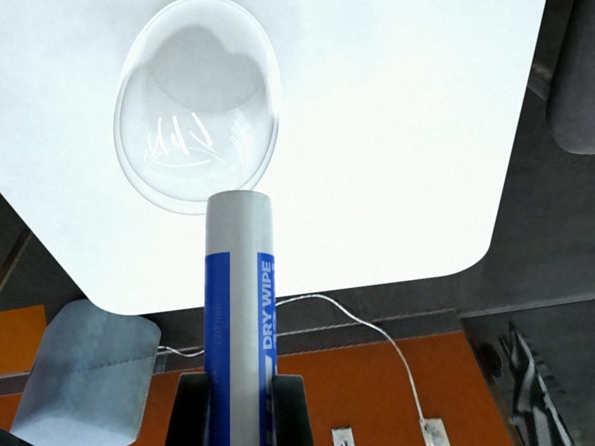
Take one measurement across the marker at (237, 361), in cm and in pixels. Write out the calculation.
Physical size ~ 1.7 cm
Endpoints: (203, 361), (276, 361)
Size in pixels = 276 - 203 = 73 px
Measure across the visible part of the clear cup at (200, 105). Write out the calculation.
Physical size ~ 7.4 cm
Endpoints: (116, 91), (279, 118)
Size in pixels = sqrt((279 - 116)**2 + (118 - 91)**2) = 165 px
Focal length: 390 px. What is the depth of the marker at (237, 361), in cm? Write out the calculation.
Distance from the camera = focal length * physical size / size in pixels = 390 * 1.7 / 73 = 9.1 cm
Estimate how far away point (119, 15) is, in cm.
23.5
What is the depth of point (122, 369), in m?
1.43
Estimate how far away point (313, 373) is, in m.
1.62
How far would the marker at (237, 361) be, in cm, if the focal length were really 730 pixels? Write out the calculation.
Distance from the camera = focal length * physical size / size in pixels = 730 * 1.7 / 73 = 17.0 cm
